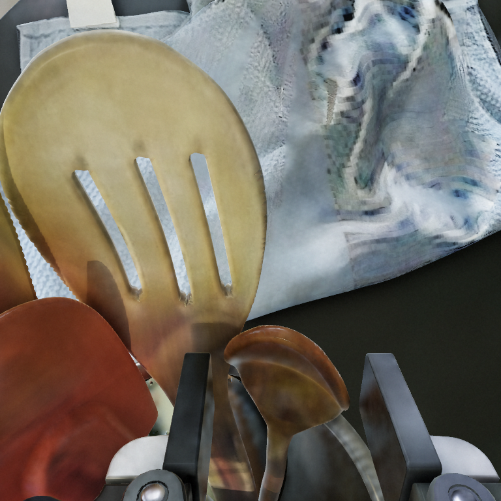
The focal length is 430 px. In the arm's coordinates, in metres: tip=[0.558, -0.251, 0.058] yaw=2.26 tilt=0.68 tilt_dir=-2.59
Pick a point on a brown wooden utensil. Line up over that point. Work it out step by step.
Brown wooden utensil: at (274, 372)
Spot straight below the gripper: (278, 371)
Error right in the image ≈ -0.001 m
Error up in the image ≈ 0.000 m
Image right, in the arm's axes = (cos(yaw), sin(yaw)) = (cos(2.26), sin(2.26)) = (-0.636, 0.772)
Image up, in the arm's axes = (-sin(yaw), cos(yaw)) = (-0.772, -0.636)
Move = error right × image right + error up × image up = -0.001 × (-0.636, 0.772) + 0.000 × (-0.772, -0.636) = (0.001, -0.001) m
Target = tip + move = (0.558, -0.251) + (0.001, -0.001) = (0.559, -0.252) m
Distance to move = √(0.001² + (-0.001)²) = 0.001 m
Lined up already (within 0.02 m)? 0.001 < 0.02, so yes
